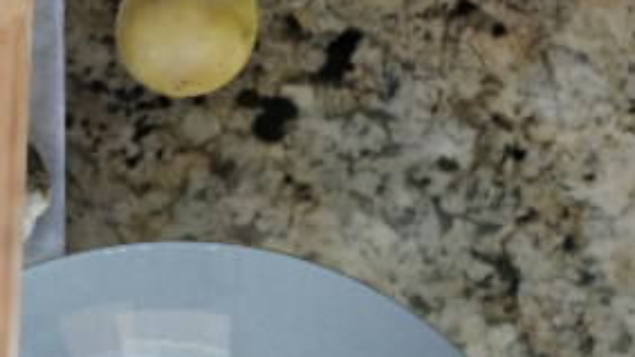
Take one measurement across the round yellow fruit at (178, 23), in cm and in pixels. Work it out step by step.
Physical size ≈ 5.8 cm
Endpoints: (116, 23), (258, 23)
Size in the image = 258 - 116 = 142 px
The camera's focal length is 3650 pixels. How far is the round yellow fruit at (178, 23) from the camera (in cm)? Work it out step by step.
Distance from the camera = focal length * physical size / size in the image = 3650 * 5.8 / 142 = 149.1 cm
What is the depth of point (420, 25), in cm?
156.3
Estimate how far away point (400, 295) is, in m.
1.492
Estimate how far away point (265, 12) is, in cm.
156.1
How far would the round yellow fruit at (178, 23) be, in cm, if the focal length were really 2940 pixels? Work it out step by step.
Distance from the camera = focal length * physical size / size in the image = 2940 * 5.8 / 142 = 120.1 cm
